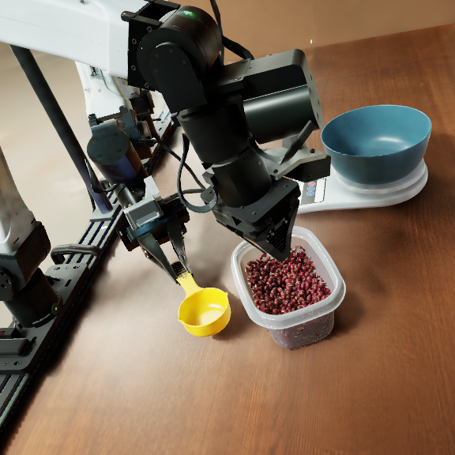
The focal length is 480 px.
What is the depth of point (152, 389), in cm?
57.7
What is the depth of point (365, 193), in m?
0.74
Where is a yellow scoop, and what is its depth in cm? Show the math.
Pixel: (208, 315)
Edges: (183, 300), (227, 294)
Apparent span = √((227 − 183)² + (300 − 294)²) = 44 px
Physical span ≈ 5.8 cm
Distance from the camera = focal length × physical span / apparent span = 480 × 5.8 / 44 = 63.3 cm
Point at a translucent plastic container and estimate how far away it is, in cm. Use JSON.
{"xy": [314, 317], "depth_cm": 52.6}
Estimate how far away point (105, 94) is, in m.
0.71
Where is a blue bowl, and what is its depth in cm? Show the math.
Pixel: (391, 154)
Edges: (322, 144), (427, 144)
Apparent span = 427 − 322 = 105 px
Physical span ≈ 16.2 cm
Distance from the camera = focal length × physical span / apparent span = 480 × 16.2 / 105 = 74.1 cm
